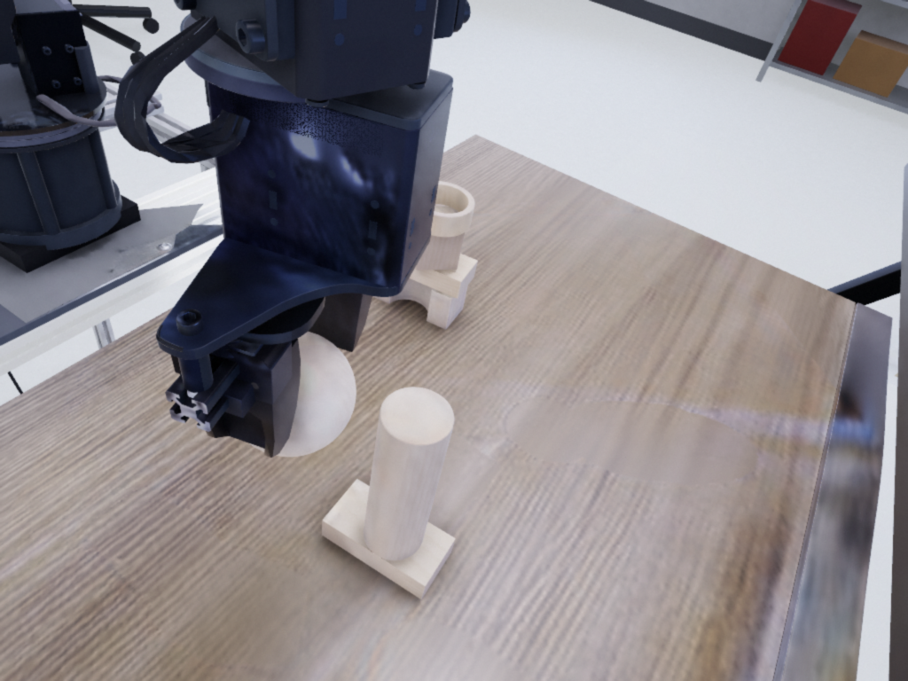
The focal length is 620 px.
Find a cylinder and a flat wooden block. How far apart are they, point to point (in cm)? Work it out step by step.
Cylinder: at (409, 466), depth ≈ 24.6 cm
Flat wooden block: at (431, 555), depth ≈ 30.2 cm
Offset across the image ≈ 5.5 cm
Depth offset = 30.2 − 24.6 = 5.6 cm
Distance = √(offset across the image² + depth offset²) = √(5.5² + 5.6²) = 7.8 cm
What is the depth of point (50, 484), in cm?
31.2
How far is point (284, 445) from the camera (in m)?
0.189
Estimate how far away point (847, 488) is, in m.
0.392
